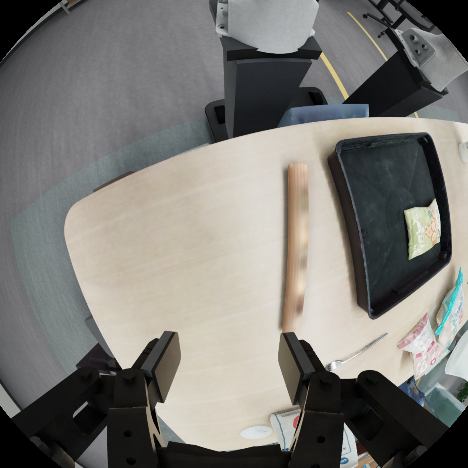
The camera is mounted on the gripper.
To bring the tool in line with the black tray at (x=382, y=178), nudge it right.
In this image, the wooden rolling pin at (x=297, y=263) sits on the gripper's right.
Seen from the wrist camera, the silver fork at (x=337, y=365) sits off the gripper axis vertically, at 19.9 cm down.
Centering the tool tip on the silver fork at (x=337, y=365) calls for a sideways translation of 20.0 cm right.
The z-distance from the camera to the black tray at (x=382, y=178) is 26.2 cm.
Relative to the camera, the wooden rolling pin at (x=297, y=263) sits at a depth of 24.5 cm.
